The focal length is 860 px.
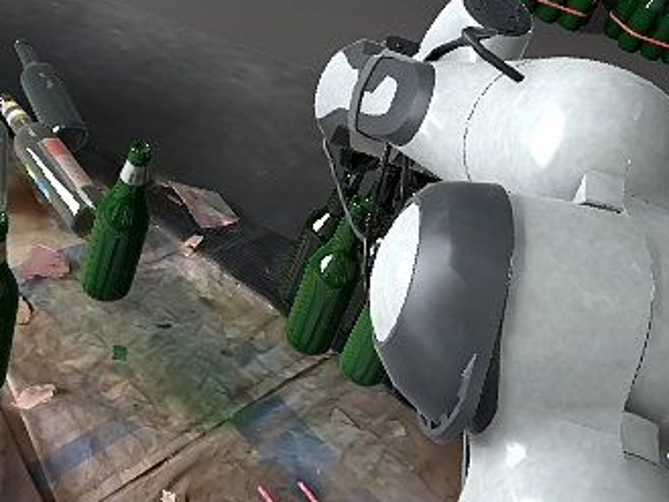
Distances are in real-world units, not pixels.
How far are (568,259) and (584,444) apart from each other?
0.078m

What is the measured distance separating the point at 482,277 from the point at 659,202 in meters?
0.126

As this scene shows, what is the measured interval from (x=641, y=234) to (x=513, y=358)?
87mm

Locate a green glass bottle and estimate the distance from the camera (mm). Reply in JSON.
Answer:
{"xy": [112, 248], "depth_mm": 1123}

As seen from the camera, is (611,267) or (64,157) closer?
(611,267)

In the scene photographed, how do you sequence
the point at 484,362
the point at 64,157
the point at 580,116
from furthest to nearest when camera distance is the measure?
1. the point at 64,157
2. the point at 580,116
3. the point at 484,362

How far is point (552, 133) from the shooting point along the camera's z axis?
435 millimetres

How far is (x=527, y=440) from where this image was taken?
0.373 m

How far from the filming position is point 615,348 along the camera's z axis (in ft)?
1.217

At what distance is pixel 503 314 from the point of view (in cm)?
36.6

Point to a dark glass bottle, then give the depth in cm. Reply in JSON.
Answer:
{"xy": [41, 92], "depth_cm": 139.4}

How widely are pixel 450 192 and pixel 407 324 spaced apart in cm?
6.3

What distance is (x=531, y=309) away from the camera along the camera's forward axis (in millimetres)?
368

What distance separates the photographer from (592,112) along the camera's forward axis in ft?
1.406

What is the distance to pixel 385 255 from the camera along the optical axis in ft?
1.316

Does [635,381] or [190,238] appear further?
[190,238]

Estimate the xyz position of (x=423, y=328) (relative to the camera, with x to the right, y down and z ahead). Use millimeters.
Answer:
(38, 33, 372)

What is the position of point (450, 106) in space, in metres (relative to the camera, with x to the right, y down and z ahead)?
(0.076, -0.094, 0.557)

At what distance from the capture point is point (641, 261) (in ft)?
1.252
